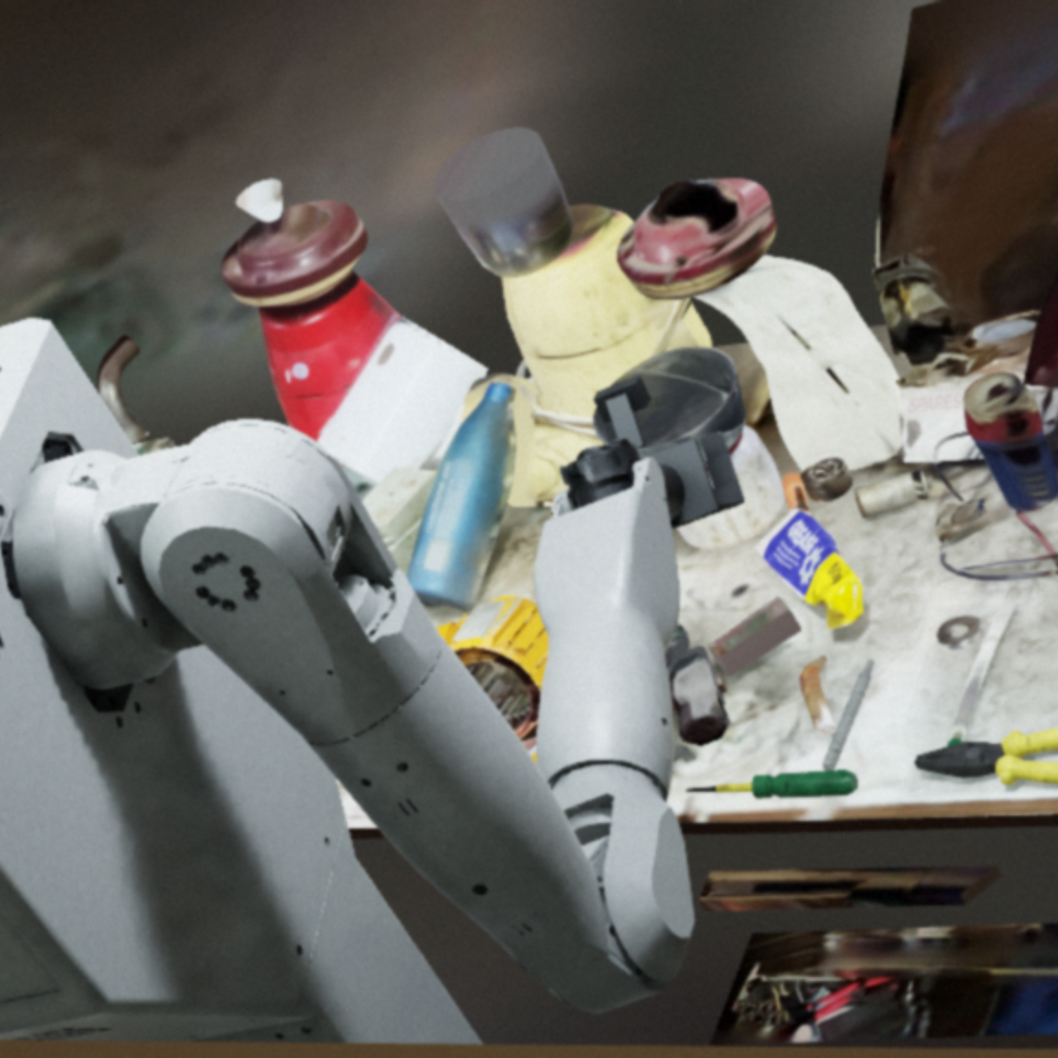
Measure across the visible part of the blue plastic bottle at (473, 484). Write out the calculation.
True span ≈ 23.4 cm
Opposite edges: (433, 605), (501, 402)
Span in the image = √((501 - 433)² + (605 - 402)²) = 214 px
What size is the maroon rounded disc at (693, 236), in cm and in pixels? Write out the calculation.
True span ≈ 16.7 cm
Opposite edges: (617, 262), (773, 210)
Span in the image = √((773 - 617)² + (262 - 210)²) = 164 px
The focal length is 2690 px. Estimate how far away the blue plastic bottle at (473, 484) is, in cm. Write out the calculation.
Depth = focal length × true span / span in the image = 2690 × 23.4 / 214 = 294.1 cm
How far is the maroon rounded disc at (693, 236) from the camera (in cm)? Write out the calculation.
Depth = focal length × true span / span in the image = 2690 × 16.7 / 164 = 273.9 cm
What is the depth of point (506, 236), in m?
2.731
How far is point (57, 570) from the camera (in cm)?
169.8
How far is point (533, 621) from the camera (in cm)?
262.9
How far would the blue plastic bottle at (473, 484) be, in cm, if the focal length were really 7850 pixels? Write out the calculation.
Depth = focal length × true span / span in the image = 7850 × 23.4 / 214 = 858.4 cm
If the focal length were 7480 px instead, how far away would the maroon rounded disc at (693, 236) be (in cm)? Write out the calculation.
Depth = focal length × true span / span in the image = 7480 × 16.7 / 164 = 761.7 cm
